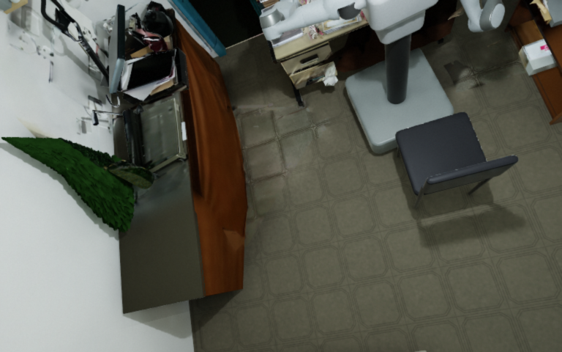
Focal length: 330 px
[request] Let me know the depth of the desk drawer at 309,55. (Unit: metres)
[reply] Roughly 2.19 m.
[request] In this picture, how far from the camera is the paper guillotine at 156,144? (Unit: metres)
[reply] Roughly 2.13 m.
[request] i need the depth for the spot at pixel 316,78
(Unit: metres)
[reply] Roughly 2.41 m.
